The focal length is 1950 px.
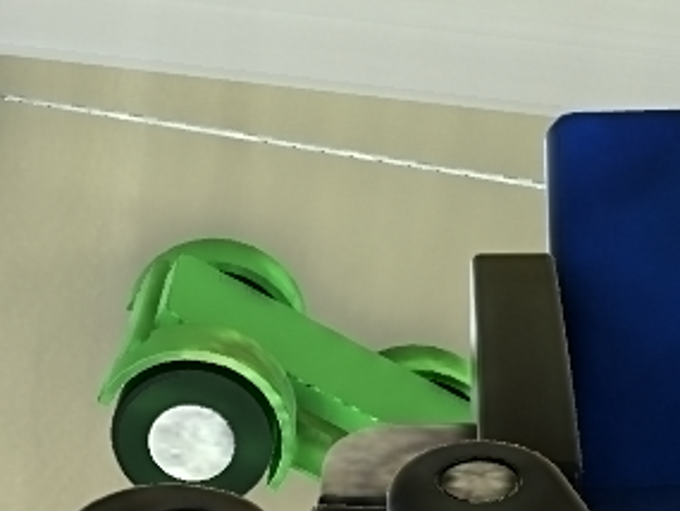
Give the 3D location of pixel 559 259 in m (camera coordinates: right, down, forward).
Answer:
(0.019, 0.000, 0.173)

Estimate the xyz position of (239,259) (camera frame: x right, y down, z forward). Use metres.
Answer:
(-0.019, 0.001, 0.377)

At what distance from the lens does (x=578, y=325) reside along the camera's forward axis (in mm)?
167

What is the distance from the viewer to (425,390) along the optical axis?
1.239 feet

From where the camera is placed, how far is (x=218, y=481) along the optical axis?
34.8 cm

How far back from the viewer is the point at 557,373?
0.472 feet

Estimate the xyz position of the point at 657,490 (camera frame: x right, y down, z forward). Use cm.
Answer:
(2.5, 1.9, 15.5)

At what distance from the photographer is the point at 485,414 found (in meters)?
0.14

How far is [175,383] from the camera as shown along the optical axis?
34.1 centimetres

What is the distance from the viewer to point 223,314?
359mm

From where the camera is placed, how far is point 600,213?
175 millimetres

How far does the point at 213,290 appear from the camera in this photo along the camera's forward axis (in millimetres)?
365
